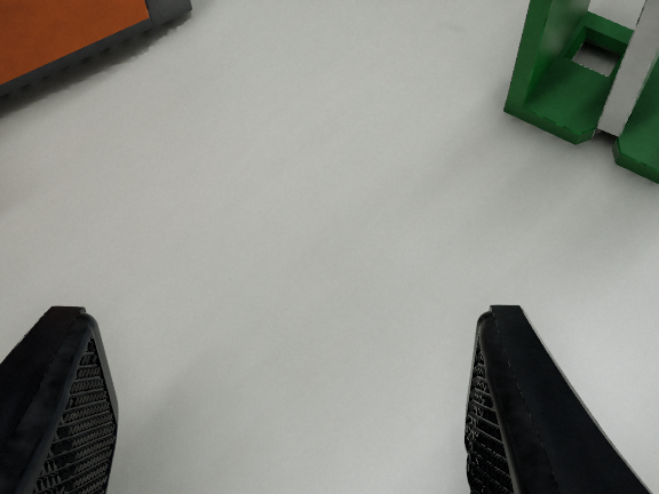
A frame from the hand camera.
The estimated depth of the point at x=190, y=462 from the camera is 0.147 metres.
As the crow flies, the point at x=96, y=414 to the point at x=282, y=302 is 0.051 metres.
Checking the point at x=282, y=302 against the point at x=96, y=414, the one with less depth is the point at x=96, y=414.
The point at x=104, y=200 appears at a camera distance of 0.174 metres.
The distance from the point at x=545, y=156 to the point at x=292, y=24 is 0.064 metres.
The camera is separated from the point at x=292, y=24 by 0.195 metres.
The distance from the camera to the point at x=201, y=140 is 0.180 metres.
